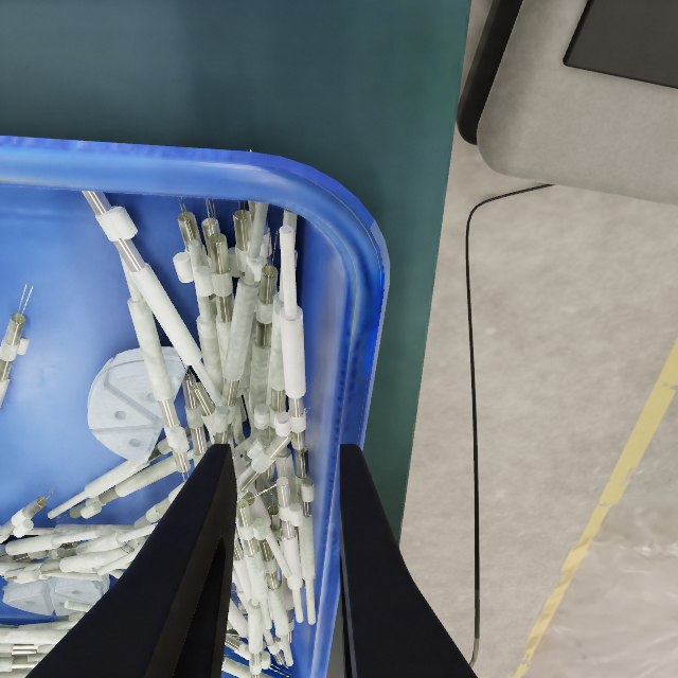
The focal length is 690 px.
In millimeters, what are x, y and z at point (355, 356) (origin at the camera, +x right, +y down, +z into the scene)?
(3, 4, 140)

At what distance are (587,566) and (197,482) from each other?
1.796m

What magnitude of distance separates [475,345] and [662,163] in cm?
49.9

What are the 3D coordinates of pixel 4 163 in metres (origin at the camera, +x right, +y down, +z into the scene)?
(-0.053, -0.028, 0.109)

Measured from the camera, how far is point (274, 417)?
162mm

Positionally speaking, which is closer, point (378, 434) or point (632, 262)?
point (378, 434)

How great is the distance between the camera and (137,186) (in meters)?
0.112

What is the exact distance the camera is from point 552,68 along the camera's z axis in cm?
64.9

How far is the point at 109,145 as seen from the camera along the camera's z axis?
109mm

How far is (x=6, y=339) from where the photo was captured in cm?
16.8

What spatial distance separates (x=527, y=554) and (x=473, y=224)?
985mm

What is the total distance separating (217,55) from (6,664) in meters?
0.226

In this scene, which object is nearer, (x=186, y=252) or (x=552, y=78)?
(x=186, y=252)

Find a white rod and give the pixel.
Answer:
(130,465)

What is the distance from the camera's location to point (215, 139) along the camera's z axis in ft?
0.455

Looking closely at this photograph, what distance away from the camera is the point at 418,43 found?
0.413 feet

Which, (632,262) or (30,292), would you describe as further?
(632,262)

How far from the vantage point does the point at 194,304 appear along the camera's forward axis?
16.6 centimetres
